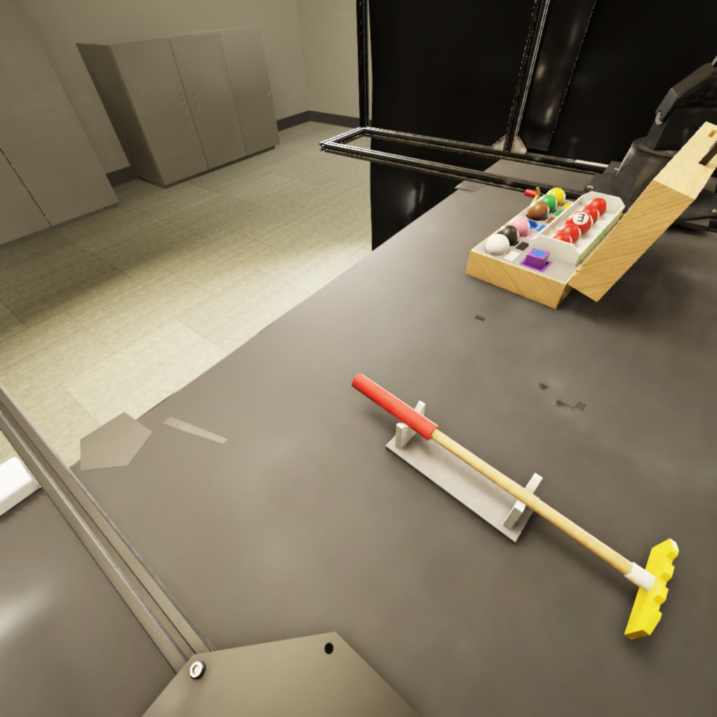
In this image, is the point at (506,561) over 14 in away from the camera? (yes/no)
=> no
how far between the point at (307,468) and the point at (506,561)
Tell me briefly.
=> Roughly 6.8 in in a straight line.
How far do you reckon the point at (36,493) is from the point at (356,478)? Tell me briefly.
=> 11.0 in
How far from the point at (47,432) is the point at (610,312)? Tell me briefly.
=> approx 64.3 in
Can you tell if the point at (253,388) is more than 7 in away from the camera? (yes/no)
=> yes
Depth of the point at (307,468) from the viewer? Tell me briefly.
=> Estimated at 12.8 in.
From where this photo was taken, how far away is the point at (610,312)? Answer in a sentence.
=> Its depth is about 18.1 in.
